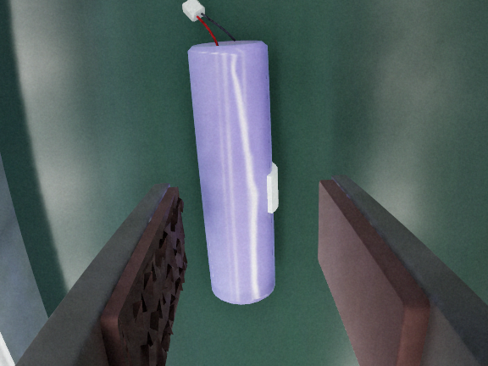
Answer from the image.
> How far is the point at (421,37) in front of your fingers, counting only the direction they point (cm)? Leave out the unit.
2.8
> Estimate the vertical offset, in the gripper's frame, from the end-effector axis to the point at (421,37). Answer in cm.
up 4.6
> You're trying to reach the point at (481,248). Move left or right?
right
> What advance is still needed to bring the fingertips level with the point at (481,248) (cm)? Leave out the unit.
4.1
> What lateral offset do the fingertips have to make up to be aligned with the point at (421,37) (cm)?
right 4.8
